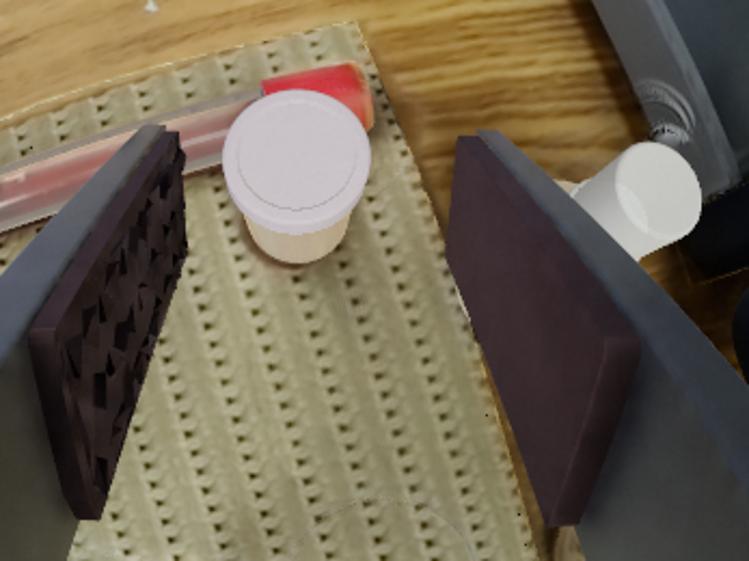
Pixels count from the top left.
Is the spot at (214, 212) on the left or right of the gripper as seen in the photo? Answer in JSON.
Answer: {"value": "left"}
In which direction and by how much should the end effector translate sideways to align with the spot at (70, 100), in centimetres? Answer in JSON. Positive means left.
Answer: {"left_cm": 5.5}
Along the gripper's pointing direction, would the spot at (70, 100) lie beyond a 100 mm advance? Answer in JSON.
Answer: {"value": false}
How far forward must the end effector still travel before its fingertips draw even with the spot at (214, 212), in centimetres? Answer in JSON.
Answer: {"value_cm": 3.8}
